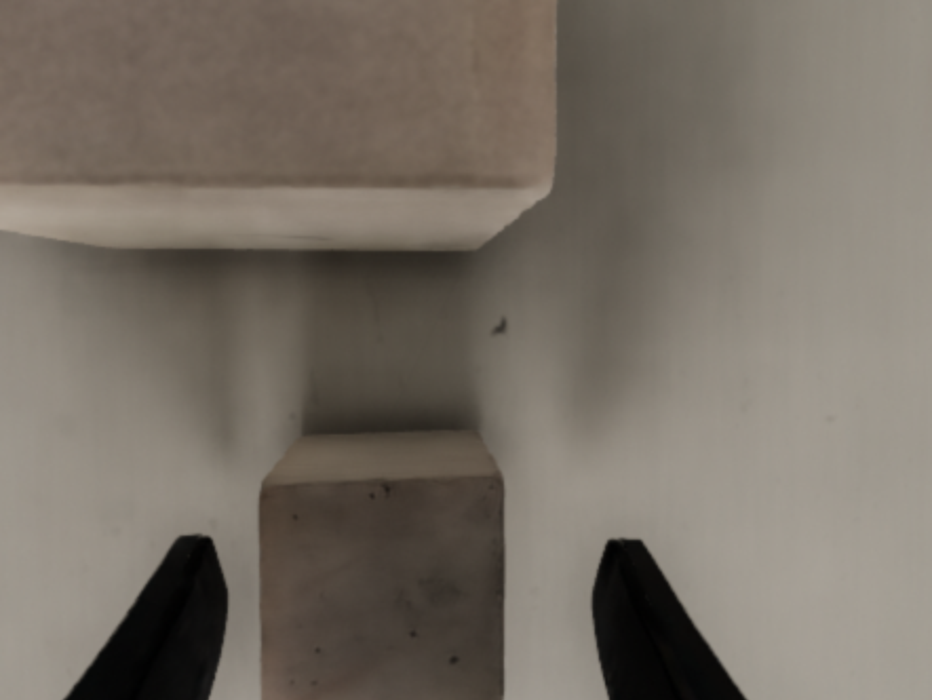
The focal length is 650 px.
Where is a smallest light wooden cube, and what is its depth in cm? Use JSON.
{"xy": [361, 625], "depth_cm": 10.5}
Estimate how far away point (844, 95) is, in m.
0.14
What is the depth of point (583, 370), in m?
0.14
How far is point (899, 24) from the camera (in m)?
0.14
